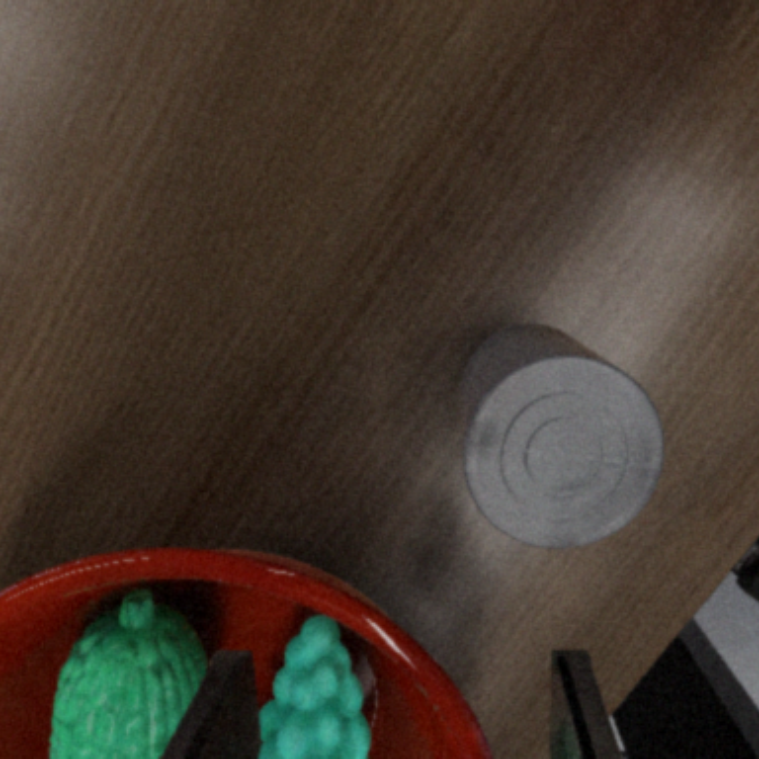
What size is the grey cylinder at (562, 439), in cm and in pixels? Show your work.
Real span ≈ 5.2 cm
Edges: (562, 332), (562, 548)
Span in the image = 548 - 332 = 216 px
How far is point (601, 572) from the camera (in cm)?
19.4
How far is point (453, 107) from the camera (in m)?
0.17
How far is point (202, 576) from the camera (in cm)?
13.5
